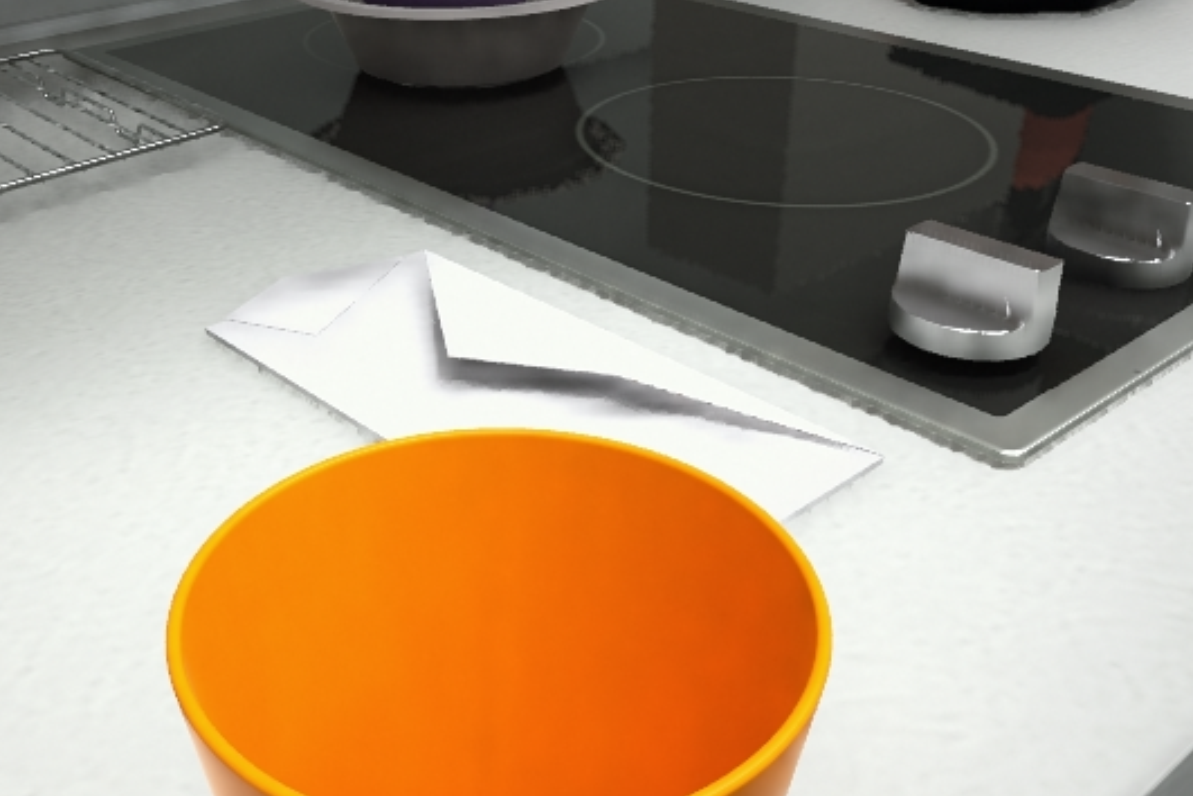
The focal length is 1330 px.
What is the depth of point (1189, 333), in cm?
36.7
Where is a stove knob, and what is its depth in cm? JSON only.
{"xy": [1000, 313], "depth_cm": 34.3}
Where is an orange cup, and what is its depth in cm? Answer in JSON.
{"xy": [603, 637], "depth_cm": 19.1}
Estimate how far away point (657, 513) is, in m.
0.179
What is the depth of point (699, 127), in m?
0.526
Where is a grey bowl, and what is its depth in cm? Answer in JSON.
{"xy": [481, 55], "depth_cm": 55.2}
